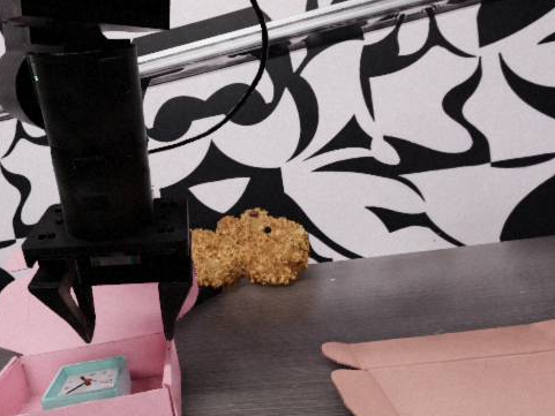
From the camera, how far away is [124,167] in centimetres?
21.0

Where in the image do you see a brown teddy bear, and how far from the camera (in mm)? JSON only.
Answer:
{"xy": [286, 257], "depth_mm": 582}

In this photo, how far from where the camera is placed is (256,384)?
33.6 centimetres

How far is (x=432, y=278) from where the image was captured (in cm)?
58.0

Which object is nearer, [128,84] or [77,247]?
[128,84]

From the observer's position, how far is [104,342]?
344 mm

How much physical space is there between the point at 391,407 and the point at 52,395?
0.25 meters

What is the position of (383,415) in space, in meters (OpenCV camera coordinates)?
(0.062, 0.134, 0.278)

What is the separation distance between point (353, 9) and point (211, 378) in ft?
2.02

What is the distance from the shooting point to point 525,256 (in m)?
0.64

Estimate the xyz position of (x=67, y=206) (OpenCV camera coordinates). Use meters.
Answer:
(-0.125, -0.001, 0.212)

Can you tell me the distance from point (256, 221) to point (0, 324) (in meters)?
0.39

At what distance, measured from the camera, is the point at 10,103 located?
224mm

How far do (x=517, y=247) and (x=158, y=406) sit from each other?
0.60m

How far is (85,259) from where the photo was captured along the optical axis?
0.723 feet

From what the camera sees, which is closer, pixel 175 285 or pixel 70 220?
pixel 70 220

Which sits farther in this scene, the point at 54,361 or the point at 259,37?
the point at 259,37

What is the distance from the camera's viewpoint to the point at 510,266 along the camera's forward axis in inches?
23.51
